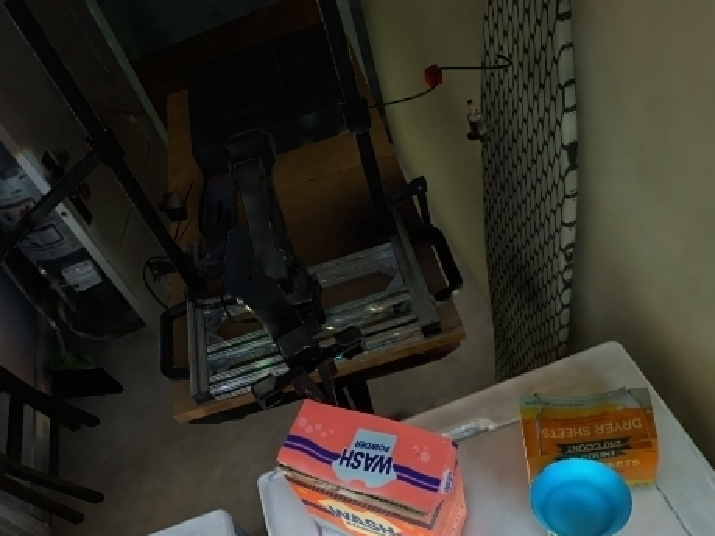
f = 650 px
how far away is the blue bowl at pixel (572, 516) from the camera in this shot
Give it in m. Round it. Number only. 0.9
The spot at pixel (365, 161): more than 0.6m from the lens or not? yep
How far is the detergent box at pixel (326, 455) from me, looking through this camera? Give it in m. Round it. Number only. 0.9
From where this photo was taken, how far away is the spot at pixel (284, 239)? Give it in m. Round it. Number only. 1.2
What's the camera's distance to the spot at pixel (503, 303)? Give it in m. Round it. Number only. 1.8
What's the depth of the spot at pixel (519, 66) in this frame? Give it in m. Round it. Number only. 1.2
